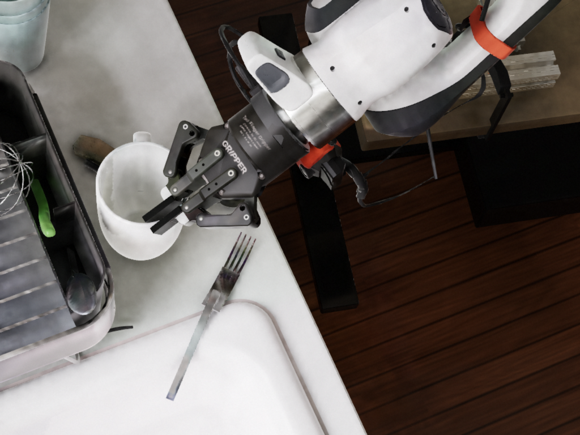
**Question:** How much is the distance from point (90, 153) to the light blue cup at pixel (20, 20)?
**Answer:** 0.18 m

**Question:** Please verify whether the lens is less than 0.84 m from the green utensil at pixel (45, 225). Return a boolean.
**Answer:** False

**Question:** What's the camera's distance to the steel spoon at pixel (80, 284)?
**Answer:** 1.15 m

